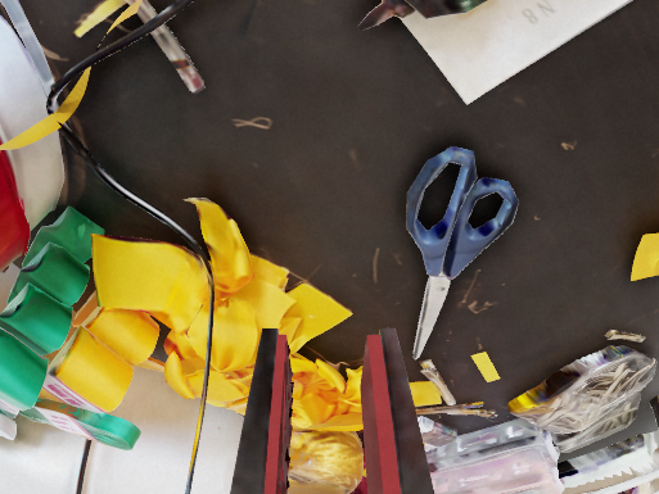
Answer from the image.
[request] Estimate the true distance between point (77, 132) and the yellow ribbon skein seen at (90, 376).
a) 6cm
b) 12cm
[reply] b) 12cm
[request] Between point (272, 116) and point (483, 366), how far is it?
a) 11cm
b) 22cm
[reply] b) 22cm
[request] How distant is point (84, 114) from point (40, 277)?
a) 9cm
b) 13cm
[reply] a) 9cm
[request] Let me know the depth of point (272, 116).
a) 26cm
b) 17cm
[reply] b) 17cm
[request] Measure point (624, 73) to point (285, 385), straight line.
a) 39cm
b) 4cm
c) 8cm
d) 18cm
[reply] d) 18cm
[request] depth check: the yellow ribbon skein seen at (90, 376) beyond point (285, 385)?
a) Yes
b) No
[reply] a) Yes
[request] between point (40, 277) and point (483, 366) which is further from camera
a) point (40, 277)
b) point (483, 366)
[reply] b) point (483, 366)
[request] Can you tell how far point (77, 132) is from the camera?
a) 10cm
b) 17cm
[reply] b) 17cm
